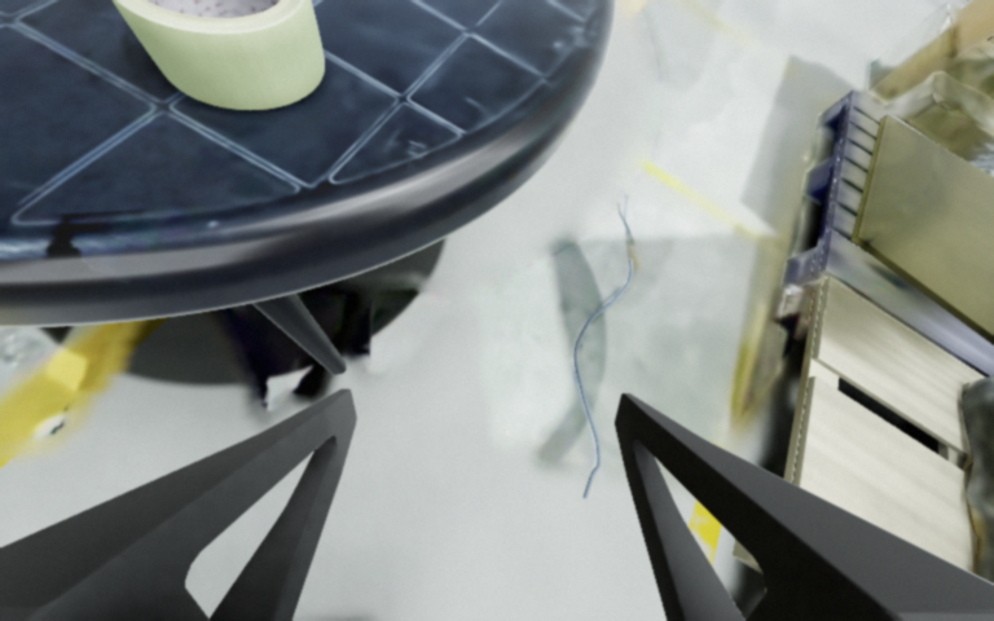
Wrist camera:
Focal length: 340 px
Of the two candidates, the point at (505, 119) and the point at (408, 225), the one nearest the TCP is the point at (408, 225).
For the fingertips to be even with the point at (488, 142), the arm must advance 20.0 centimetres.
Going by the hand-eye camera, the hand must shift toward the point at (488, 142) up.
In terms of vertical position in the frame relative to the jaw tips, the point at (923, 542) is further down.
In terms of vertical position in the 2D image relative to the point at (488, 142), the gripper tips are further down.
